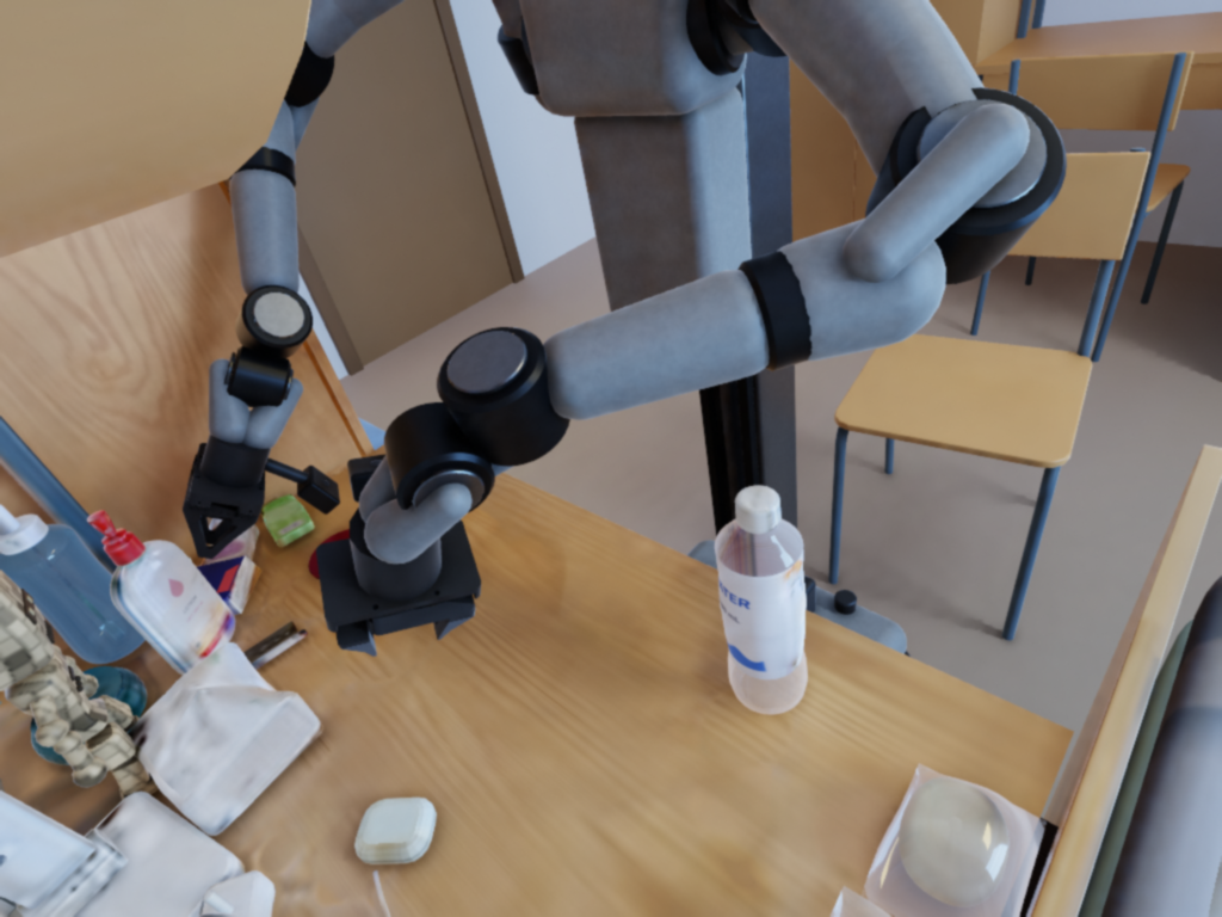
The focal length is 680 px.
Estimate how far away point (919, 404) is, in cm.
131.4
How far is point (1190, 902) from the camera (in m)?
0.413
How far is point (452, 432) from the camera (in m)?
0.392
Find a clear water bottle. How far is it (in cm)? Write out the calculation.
Pixel: (775, 660)
Endpoints: (723, 618), (805, 613)
Apparent size = sqrt((805 - 723)^2 + (618 - 613)^2) = 82 px
True size: about 5.8 cm
Distance = focal length * true size / apparent size = 680 * 5.8 / 82 = 48.1 cm
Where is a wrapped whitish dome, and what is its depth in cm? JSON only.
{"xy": [937, 825], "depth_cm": 41.4}
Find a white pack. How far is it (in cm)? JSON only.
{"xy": [220, 759], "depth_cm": 53.6}
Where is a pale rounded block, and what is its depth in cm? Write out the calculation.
Pixel: (387, 828)
Endpoints: (358, 831), (433, 831)
Apparent size = 433 - 358 = 75 px
True size: about 5.7 cm
Distance = focal length * true size / apparent size = 680 * 5.7 / 75 = 51.7 cm
